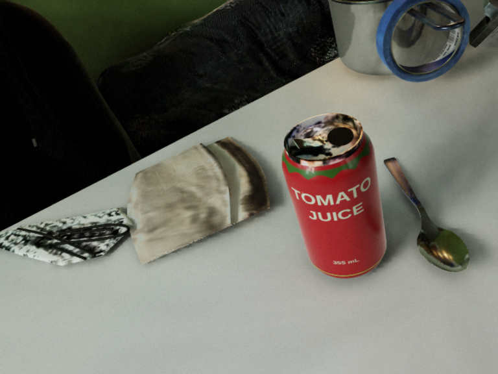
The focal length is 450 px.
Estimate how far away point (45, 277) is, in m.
0.475
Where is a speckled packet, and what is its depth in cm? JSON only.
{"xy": [100, 228], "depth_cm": 49.4}
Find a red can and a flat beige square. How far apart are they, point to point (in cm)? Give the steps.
Red can: pixel (343, 175), depth ~ 29.7 cm
Flat beige square: pixel (220, 169), depth ~ 50.7 cm
Offset in the image plane ~ 9.4 cm
Depth offset = 50.7 - 29.7 = 21.0 cm
Distance = sqrt(offset in the image plane**2 + depth offset**2) = sqrt(9.4**2 + 21.0**2) = 23.0 cm
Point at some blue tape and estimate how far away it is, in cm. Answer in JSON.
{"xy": [455, 39], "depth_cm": 50.0}
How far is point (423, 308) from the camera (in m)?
0.332
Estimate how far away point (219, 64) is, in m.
0.976
